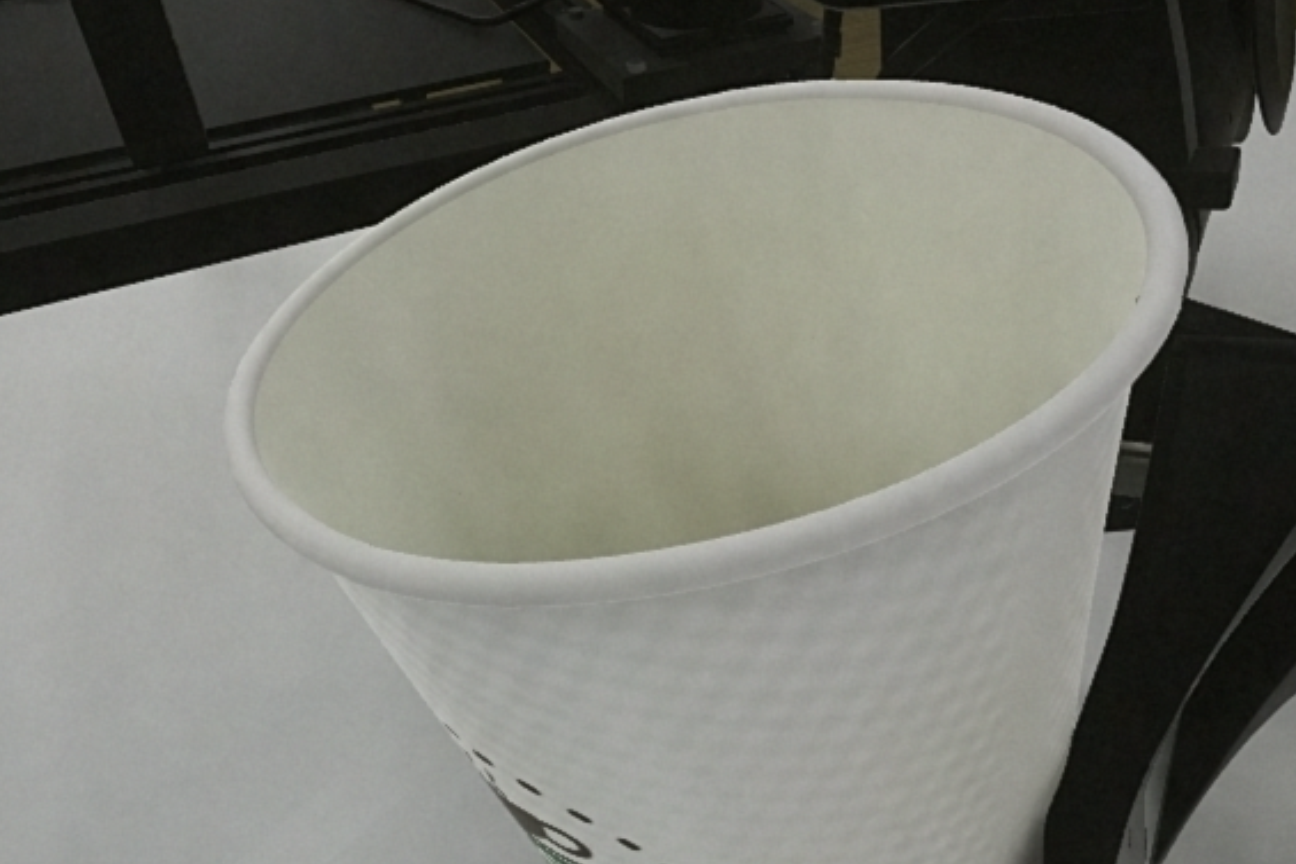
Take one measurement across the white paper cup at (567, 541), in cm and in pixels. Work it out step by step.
True span ≈ 7.3 cm
Edge pixels: (232, 473), (1084, 647)
Apparent span = √((1084 − 232)² + (647 − 473)²) = 870 px
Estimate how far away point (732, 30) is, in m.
0.56
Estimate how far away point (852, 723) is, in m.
0.08
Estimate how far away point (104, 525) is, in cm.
36.7
